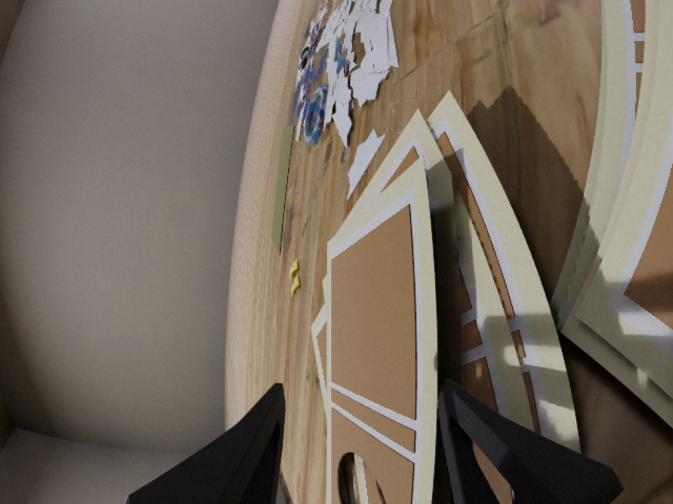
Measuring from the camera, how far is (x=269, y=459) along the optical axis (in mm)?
94

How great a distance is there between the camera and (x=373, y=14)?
0.34 m

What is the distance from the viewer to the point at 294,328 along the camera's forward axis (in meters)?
0.54

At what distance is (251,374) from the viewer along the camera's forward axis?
100.6cm

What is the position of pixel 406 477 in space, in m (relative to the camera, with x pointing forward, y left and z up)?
(0.125, -0.033, -0.107)

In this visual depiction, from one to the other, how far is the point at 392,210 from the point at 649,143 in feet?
0.43

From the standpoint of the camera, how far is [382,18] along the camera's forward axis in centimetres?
31.9

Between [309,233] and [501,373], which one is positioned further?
[309,233]

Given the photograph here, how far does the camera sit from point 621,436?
80 mm

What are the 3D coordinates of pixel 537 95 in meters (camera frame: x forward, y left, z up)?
(0.139, -0.110, 0.086)

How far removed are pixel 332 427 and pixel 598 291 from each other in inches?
8.40

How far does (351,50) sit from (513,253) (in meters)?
0.41

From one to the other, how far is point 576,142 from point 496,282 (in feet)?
0.27

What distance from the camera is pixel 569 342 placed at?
117mm

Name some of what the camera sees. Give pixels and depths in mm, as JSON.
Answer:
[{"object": "blue tape roll", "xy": [322, 91], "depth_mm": 485}, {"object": "card scrap", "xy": [348, 22], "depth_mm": 428}]

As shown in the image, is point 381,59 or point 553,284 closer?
point 553,284

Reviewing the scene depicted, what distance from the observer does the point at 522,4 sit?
0.14m

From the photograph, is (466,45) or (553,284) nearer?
(553,284)
